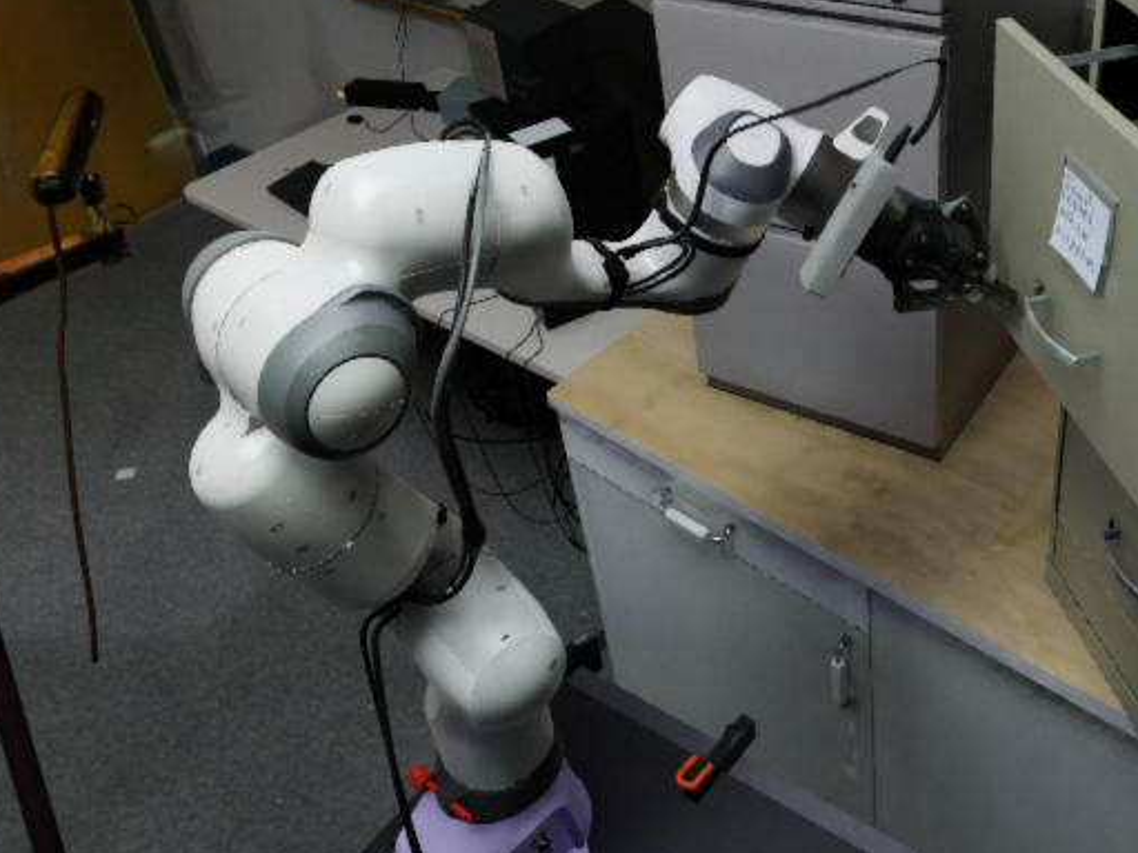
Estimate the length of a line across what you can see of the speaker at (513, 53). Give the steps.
True span ≈ 21.5 cm
Endpoints: (473, 62), (586, 37)
Apparent span = √((586 − 473)² + (62 − 37)²) = 116 px
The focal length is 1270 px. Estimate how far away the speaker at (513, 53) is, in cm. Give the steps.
Depth = focal length × true span ÷ apparent span = 1270 × 21.5 ÷ 116 = 235.4 cm
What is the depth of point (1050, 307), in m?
1.10
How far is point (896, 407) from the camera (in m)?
1.68
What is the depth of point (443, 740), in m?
1.15
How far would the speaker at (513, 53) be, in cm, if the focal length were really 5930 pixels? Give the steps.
Depth = focal length × true span ÷ apparent span = 5930 × 21.5 ÷ 116 = 1099.1 cm
